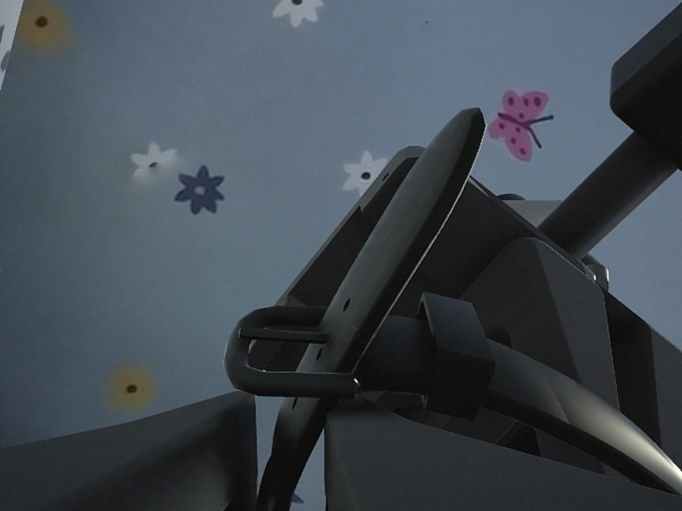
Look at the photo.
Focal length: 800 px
the spot at pixel <31, 63> z-depth: 58.5 cm
the black wristwatch @ <352, 345> range from camera: 7.4 cm
camera depth of the spot at pixel <55, 428>: 65.4 cm
the spot at pixel <587, 113> distance from viewpoint: 60.0 cm
the spot at pixel <231, 327> distance to camera: 63.5 cm
camera-to-spot at pixel <222, 307> distance: 63.1 cm
the spot at pixel <394, 352> depth: 7.9 cm
